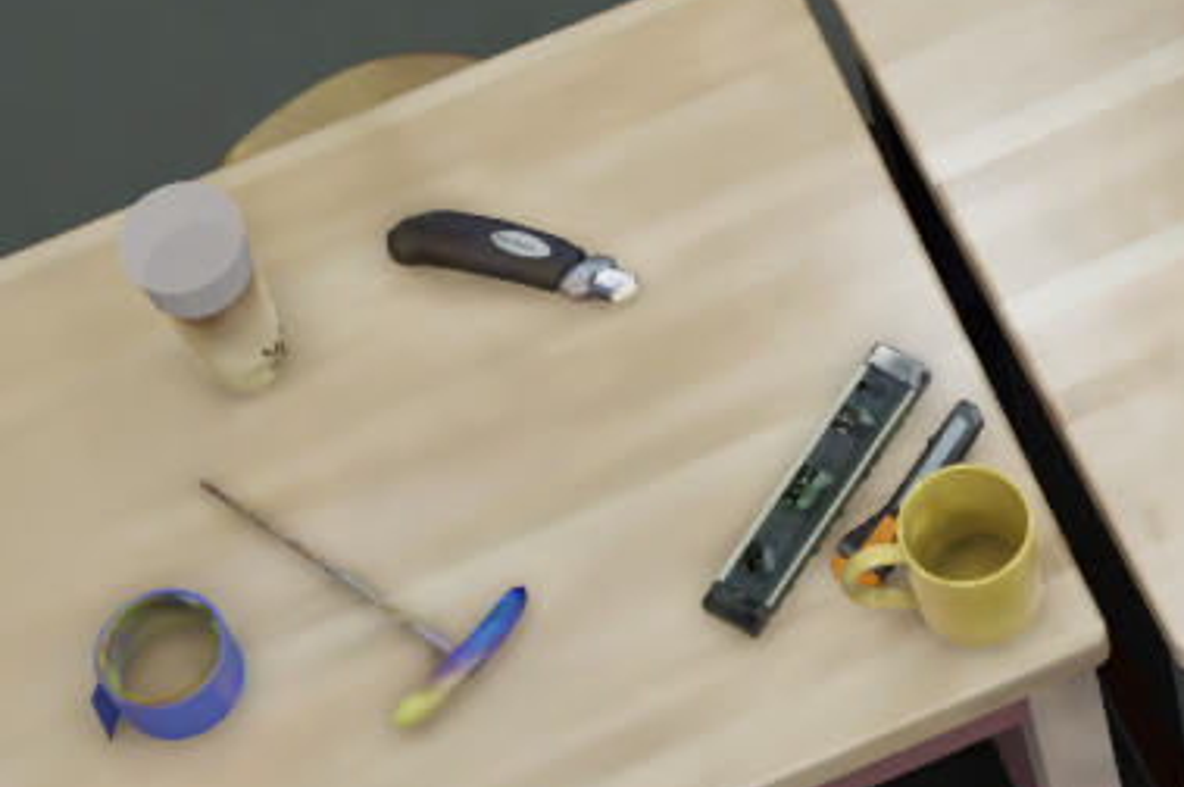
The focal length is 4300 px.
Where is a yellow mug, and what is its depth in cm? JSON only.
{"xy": [966, 573], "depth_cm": 277.7}
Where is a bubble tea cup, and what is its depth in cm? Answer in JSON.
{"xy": [173, 232], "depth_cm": 277.2}
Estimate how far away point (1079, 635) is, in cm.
275.1
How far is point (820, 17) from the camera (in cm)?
415.7
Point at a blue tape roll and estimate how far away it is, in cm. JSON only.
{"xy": [207, 701], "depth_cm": 275.8}
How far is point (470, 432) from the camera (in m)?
2.869
